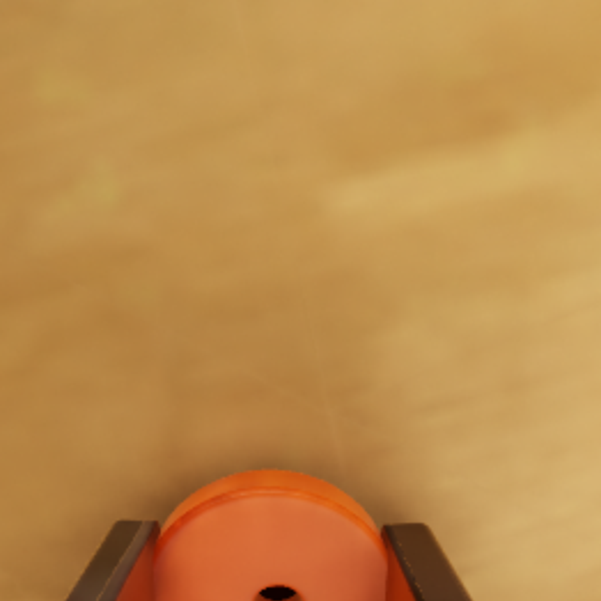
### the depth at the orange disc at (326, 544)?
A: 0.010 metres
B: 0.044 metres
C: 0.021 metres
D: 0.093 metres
D

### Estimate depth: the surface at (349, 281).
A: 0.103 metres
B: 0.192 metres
A

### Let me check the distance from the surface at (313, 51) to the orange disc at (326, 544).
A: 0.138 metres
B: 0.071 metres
B

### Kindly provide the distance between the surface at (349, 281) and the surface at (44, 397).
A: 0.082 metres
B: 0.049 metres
B

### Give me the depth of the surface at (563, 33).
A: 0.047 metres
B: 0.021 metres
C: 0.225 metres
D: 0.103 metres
D

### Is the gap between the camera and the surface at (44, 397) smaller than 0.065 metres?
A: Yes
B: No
B

